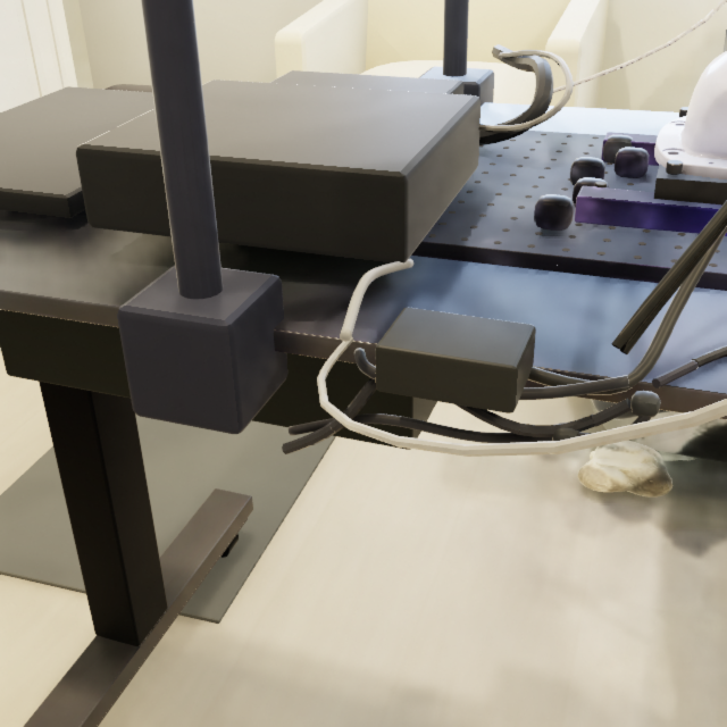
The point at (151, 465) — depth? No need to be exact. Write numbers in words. one hundred seventy-six centimetres
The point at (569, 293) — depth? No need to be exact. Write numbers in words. sixty-four centimetres
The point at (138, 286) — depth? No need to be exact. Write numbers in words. sixty-eight centimetres
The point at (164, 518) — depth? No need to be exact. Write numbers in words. one hundred sixty-two centimetres
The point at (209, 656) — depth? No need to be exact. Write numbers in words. one hundred thirty-five centimetres
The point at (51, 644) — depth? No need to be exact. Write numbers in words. one hundred thirty-eight centimetres
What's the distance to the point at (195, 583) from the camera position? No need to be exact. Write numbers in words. one hundred thirty-nine centimetres
